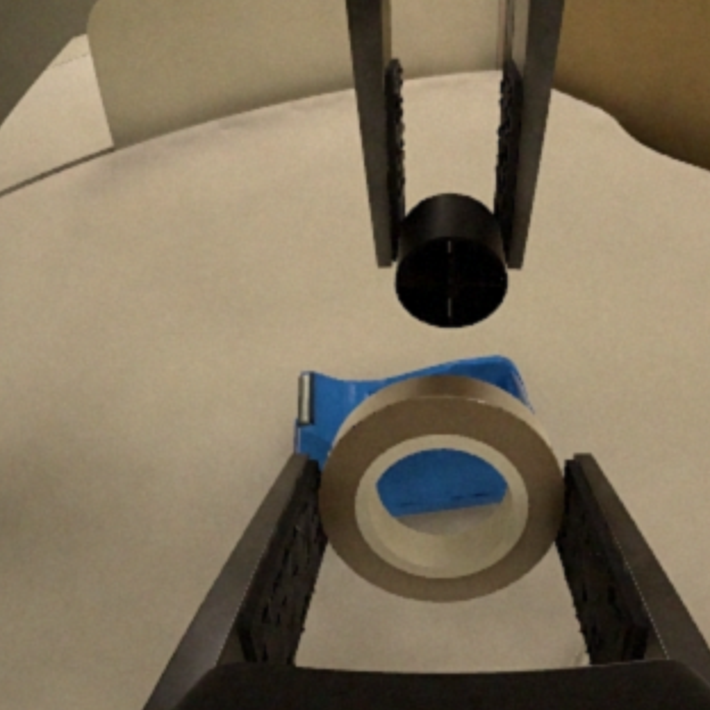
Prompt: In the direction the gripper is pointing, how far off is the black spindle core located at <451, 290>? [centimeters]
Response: 2.3 centimeters

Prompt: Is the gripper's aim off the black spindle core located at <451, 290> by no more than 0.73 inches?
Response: nope

